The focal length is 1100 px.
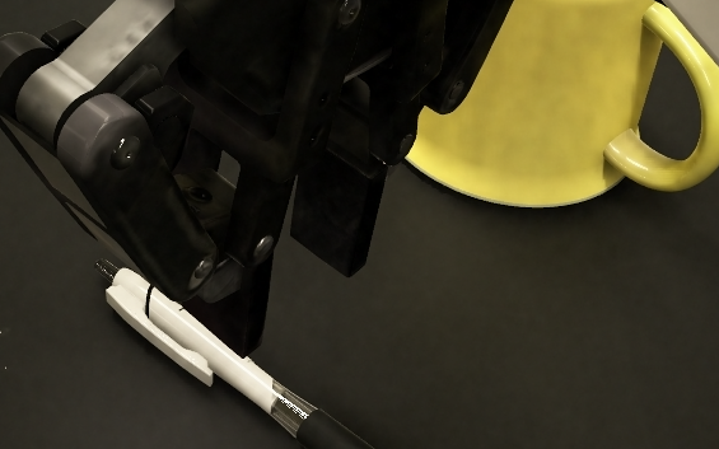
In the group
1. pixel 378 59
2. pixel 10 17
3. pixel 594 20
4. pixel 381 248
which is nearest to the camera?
pixel 378 59

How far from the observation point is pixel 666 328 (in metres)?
0.34

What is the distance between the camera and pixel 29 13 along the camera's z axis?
0.43 meters

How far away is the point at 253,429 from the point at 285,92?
0.434ft

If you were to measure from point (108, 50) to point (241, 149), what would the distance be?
0.04m

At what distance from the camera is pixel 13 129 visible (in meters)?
0.17

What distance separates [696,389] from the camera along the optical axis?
1.069 feet

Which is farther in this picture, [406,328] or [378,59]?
[406,328]

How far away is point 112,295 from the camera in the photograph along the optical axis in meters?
0.32

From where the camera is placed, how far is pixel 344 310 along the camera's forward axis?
1.102 ft

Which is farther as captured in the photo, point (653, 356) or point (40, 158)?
point (653, 356)

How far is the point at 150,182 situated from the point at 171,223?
0.01 m

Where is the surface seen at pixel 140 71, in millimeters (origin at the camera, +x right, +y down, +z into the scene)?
(-34, -24, 173)

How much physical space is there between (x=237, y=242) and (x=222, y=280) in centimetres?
1.4

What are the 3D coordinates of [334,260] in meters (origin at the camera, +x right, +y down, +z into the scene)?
(-0.006, 0.009, 0.280)

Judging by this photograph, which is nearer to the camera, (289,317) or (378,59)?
(378,59)

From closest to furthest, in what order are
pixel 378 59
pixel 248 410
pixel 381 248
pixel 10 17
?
1. pixel 378 59
2. pixel 248 410
3. pixel 381 248
4. pixel 10 17

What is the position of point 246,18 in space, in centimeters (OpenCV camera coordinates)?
(-1.8, -3.3, 17.8)

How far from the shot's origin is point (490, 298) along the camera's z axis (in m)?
0.34

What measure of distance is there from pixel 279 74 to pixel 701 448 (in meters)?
0.18

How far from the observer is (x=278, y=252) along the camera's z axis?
351 mm

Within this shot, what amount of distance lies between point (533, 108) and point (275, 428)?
12.9cm

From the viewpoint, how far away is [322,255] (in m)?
0.28
